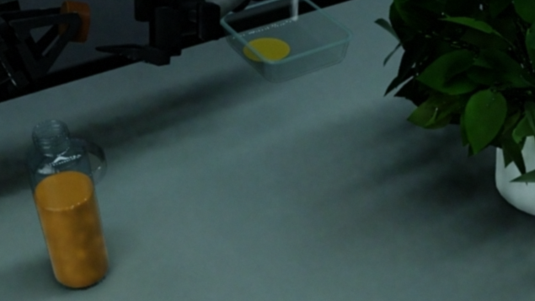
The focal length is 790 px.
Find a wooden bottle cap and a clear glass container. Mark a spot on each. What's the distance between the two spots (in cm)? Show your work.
Wooden bottle cap: at (85, 26), depth: about 91.5 cm
Clear glass container: at (285, 25), depth: about 141.3 cm
Difference in the image plane: about 25.4 cm
Depth difference = 141.3 - 91.5 = 49.8 cm
Straight-line distance = sqrt(difference in the image plane^2 + depth difference^2) = sqrt(25.4^2 + 49.8^2) = 55.9 cm
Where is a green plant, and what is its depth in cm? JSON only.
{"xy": [469, 67], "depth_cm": 84.8}
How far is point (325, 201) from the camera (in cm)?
104.5
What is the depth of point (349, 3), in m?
1.483
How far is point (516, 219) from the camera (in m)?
1.012
